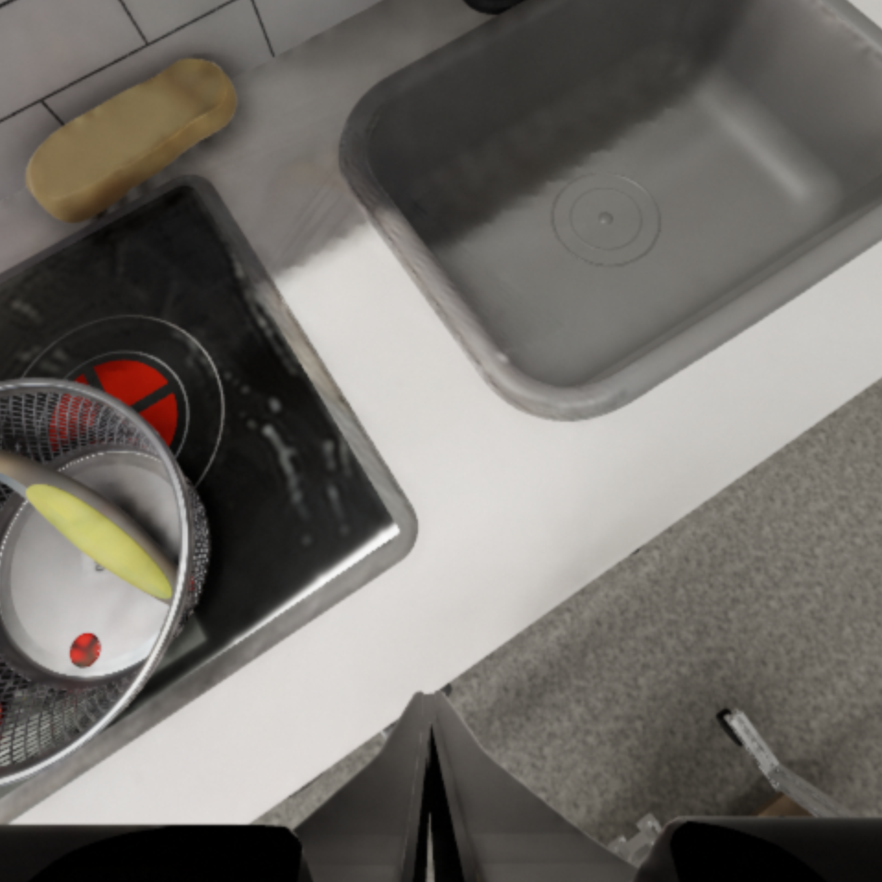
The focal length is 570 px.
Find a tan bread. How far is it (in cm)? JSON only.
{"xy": [89, 144], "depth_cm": 24.1}
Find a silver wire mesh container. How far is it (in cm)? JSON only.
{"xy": [37, 610], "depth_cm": 20.4}
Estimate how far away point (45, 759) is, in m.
0.145
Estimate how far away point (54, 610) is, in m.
0.204
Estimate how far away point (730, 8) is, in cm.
30.4
